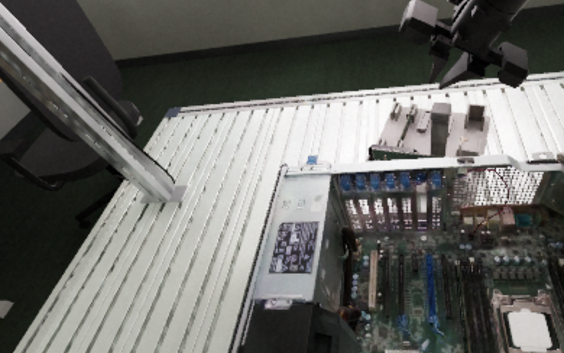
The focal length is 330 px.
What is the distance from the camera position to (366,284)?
0.476 metres

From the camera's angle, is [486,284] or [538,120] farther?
[538,120]

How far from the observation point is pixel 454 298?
41.4 centimetres

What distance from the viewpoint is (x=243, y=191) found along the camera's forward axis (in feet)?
2.340

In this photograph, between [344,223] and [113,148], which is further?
[113,148]

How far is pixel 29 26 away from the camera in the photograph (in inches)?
52.24

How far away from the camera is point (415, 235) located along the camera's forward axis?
491 mm

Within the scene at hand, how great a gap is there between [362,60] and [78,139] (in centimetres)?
172.7

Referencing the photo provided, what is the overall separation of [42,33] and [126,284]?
3.671 feet

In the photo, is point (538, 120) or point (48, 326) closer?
point (538, 120)

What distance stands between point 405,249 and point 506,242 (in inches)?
5.79

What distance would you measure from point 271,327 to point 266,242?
97 millimetres

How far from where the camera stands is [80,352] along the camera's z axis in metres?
0.617

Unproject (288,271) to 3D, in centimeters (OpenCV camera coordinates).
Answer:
(1.8, 10.3, 37.4)

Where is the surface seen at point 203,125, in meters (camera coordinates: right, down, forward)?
(-0.171, -0.134, 0.910)

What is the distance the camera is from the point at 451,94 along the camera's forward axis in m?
0.679

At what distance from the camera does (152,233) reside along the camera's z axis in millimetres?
727

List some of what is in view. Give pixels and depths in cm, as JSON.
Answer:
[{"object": "silver cpu chip", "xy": [522, 329], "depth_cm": 35.5}]
